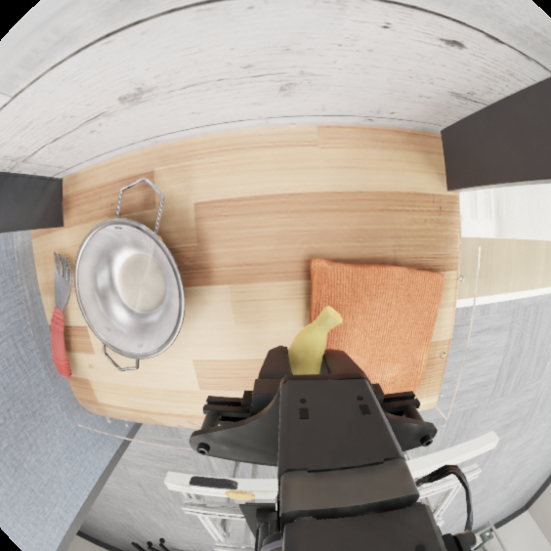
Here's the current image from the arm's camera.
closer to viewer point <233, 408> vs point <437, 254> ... Point <233, 408>.
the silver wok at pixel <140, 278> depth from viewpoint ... 18.3cm.
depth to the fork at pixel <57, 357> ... 19.0cm.
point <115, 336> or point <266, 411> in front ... Point <266, 411>.
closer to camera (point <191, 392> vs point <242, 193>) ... Point <242, 193>.
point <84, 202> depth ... 17.5cm.
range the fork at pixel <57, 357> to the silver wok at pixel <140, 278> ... 14.3cm.
